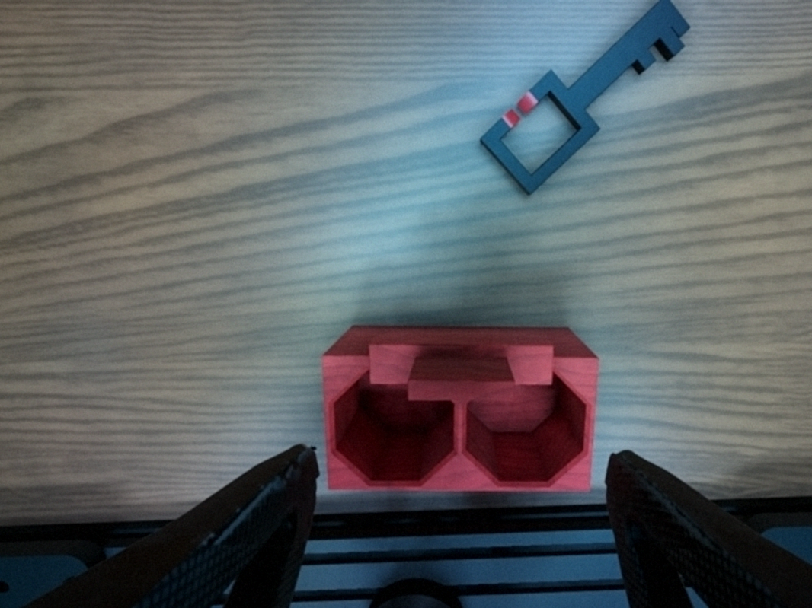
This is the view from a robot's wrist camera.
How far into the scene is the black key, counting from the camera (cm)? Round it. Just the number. 18
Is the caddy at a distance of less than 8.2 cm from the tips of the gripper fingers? Yep.
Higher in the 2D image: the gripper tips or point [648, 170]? Point [648, 170].
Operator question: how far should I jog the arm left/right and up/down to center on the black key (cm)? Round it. 8 to the right and 10 up
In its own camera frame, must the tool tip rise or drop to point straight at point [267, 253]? up
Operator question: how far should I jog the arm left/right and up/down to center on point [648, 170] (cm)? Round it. 8 to the right and 5 up
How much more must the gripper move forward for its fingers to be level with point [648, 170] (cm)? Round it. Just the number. 13
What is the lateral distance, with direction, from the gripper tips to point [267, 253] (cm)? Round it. 9 to the left
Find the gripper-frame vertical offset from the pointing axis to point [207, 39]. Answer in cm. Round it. 10 up
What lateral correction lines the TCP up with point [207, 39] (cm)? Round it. 11 to the left
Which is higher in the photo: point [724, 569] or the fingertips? The fingertips.
